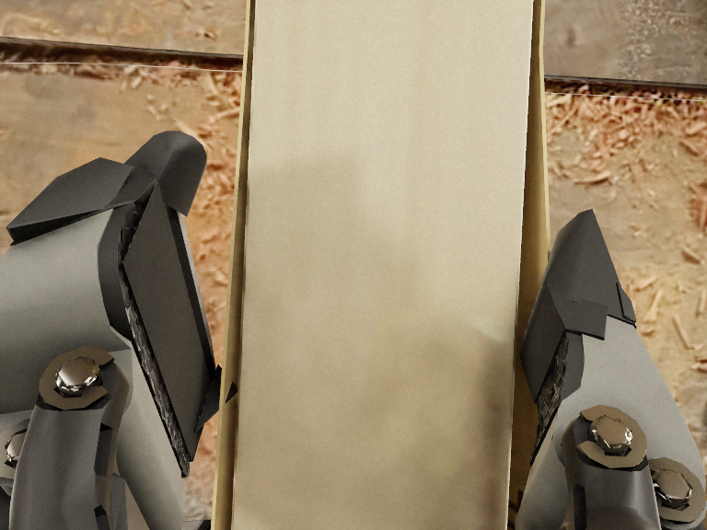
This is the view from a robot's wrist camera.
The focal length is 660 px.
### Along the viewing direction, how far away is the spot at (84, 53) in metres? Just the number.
0.336

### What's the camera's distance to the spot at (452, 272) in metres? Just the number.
0.122

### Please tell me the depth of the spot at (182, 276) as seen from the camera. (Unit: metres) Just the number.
0.111

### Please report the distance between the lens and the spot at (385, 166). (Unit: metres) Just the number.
0.121

